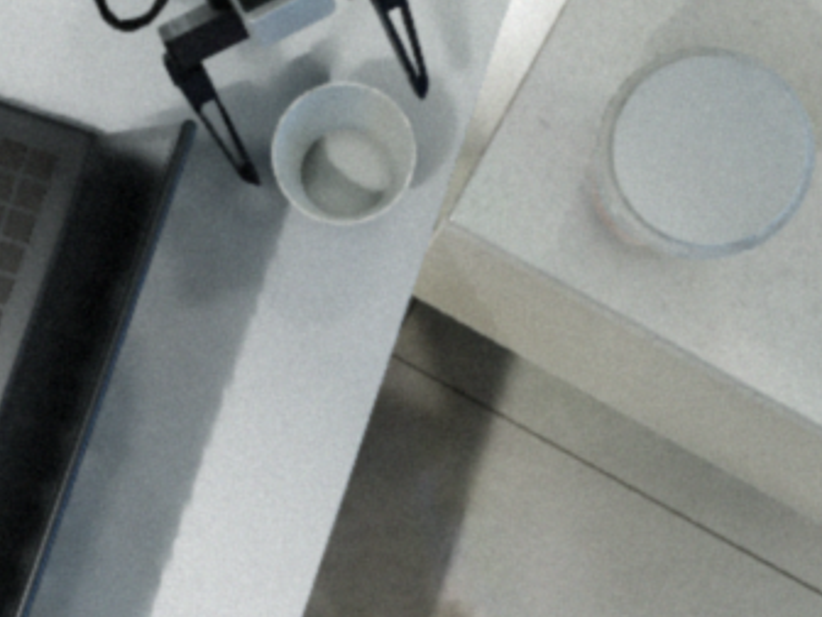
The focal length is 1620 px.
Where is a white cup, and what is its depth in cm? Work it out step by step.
Pixel: (353, 126)
Edge pixels: (279, 185), (408, 121)
Size in the image = √((408 − 279)² + (185 − 121)²) = 144 px
Real size ≈ 7.6 cm
Distance from the camera = focal length × real size ÷ size in the image = 1620 × 7.6 ÷ 144 = 85.5 cm
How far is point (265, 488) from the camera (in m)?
0.936
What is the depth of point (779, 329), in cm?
82.9
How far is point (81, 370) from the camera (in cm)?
73.9
